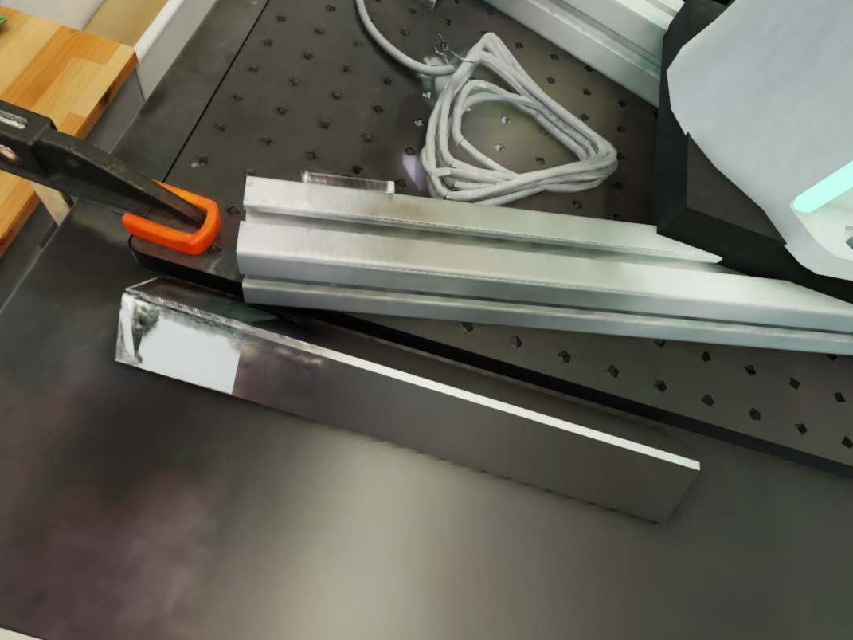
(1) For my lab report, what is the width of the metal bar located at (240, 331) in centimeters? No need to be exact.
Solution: Approximately 5cm.
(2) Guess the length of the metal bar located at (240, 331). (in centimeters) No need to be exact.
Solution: Approximately 26cm.
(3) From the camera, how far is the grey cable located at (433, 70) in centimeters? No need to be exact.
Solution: Approximately 28cm.
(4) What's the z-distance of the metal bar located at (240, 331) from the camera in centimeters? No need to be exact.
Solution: Approximately 20cm.
